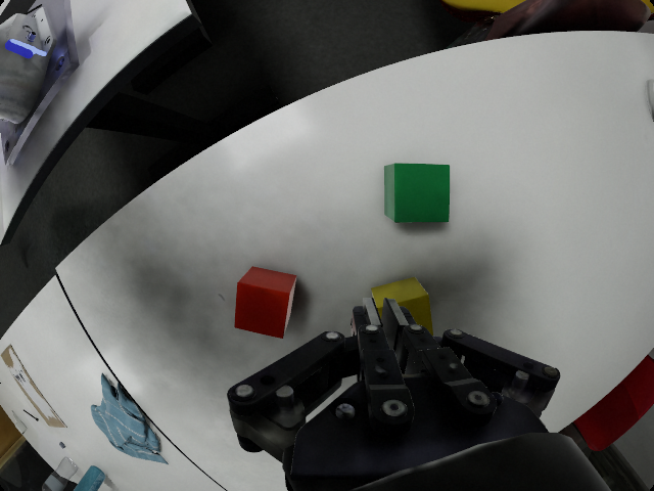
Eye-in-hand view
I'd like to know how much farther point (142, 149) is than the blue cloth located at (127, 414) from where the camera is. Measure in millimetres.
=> 617 millimeters.
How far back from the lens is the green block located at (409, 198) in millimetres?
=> 221 millimeters.
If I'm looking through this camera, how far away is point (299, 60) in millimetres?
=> 877 millimeters.
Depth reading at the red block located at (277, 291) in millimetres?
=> 243 millimeters.
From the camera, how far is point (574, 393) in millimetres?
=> 340 millimeters.
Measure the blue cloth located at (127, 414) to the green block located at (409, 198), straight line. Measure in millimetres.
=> 560 millimeters.
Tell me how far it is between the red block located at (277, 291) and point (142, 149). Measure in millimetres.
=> 1126 millimeters.
